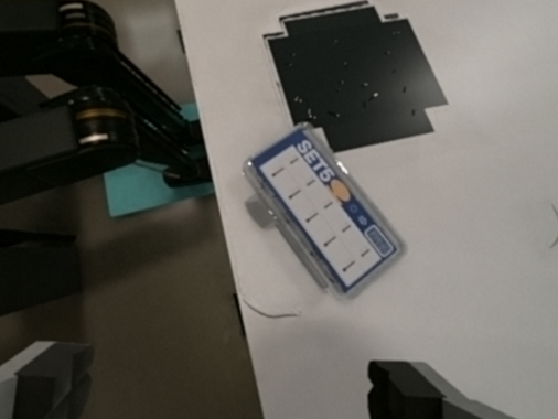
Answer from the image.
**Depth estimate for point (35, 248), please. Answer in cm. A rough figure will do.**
63

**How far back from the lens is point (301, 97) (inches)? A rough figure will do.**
10

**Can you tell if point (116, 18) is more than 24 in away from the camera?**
yes

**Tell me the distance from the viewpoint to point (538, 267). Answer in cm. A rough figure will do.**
27

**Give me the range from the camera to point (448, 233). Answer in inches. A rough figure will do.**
10

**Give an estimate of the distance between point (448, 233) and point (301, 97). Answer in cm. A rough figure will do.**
17

